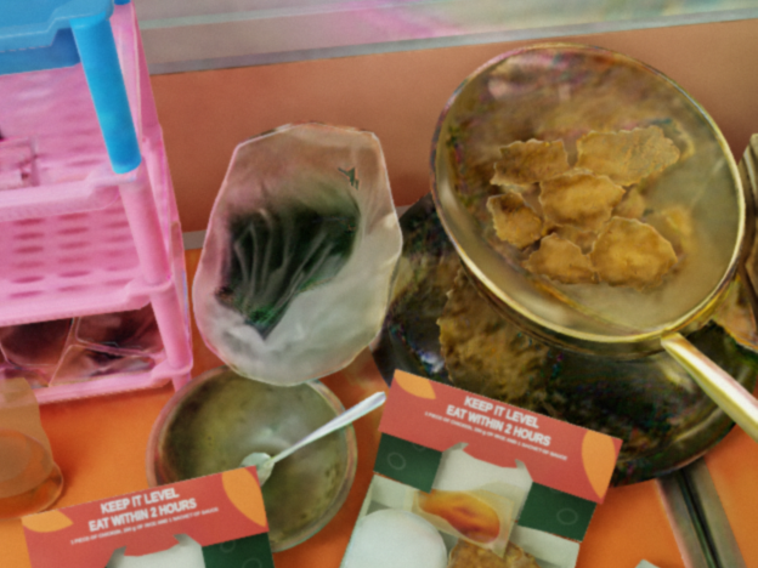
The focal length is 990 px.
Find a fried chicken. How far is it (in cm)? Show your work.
Location: (621, 262)
Endpoints: (598, 234), (663, 279)
Apparent size = sqrt((663 - 598)^2 + (279 - 234)^2) = 79 px
Physical size ≈ 7.1 cm
Distance from the camera = focal length * physical size / apparent size = 990 * 7.1 / 79 = 89.0 cm
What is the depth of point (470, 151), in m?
0.965
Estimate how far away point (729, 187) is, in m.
0.945
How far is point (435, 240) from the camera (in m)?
1.013
